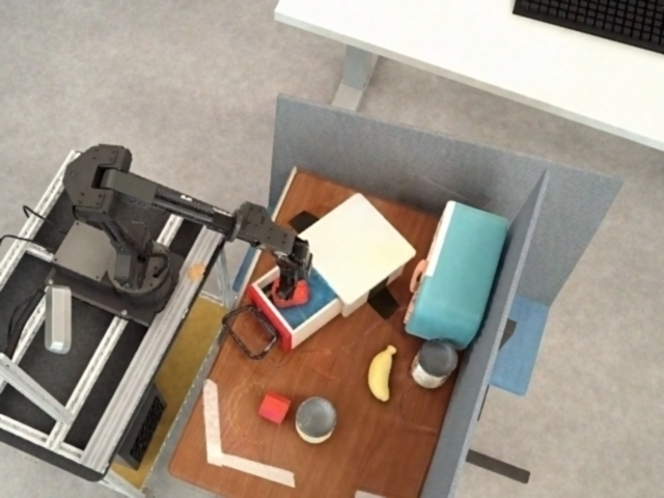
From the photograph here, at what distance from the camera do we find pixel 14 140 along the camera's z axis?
2315 mm

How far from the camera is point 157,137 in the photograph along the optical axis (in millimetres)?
2344

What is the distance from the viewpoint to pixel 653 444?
2086 mm

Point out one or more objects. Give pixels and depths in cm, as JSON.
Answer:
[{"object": "yellow toy banana", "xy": [381, 381], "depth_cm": 139.7}, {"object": "teal toy microwave", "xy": [451, 304], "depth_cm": 132.7}, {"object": "white drawer cabinet", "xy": [353, 263], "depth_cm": 139.6}, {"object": "red hexagonal block", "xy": [278, 405], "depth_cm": 136.3}]

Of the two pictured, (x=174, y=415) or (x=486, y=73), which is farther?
(x=174, y=415)

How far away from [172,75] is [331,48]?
0.48 meters

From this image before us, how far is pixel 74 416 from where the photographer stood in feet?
4.51

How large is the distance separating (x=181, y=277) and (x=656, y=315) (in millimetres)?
1364

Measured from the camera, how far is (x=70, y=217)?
1.54 m

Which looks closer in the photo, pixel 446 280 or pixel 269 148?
pixel 446 280

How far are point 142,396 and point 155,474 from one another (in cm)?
64.7

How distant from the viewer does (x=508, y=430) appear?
207.9 cm

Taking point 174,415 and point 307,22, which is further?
point 174,415

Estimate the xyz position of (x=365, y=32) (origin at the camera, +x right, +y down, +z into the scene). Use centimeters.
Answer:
(6.7, -42.7, 164.3)

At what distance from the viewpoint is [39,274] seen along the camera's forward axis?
4.902 feet

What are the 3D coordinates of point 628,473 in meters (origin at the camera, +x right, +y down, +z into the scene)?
(0.731, 0.554, 2.054)

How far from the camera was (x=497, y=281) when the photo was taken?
54.06 inches

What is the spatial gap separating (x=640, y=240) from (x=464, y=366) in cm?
111.9
